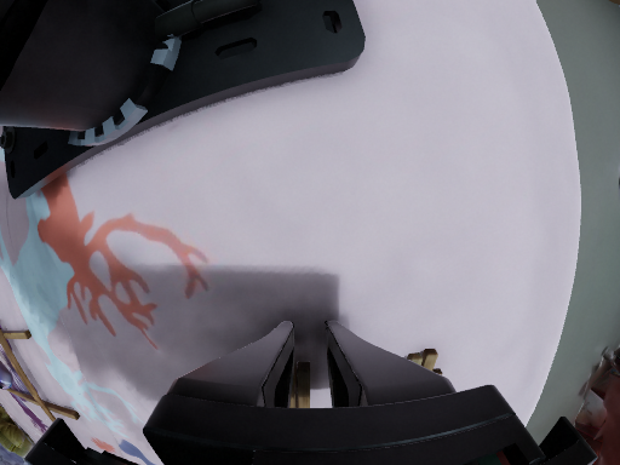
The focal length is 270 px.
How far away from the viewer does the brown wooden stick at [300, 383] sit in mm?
about 119 mm
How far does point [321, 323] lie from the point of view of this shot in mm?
about 116 mm
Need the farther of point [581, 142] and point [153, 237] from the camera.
point [581, 142]
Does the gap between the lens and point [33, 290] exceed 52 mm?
yes
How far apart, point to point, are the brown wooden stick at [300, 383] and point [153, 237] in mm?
about 97 mm
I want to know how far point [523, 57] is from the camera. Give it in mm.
about 87 mm
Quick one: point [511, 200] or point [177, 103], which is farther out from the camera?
point [511, 200]
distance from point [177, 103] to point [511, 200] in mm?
about 148 mm
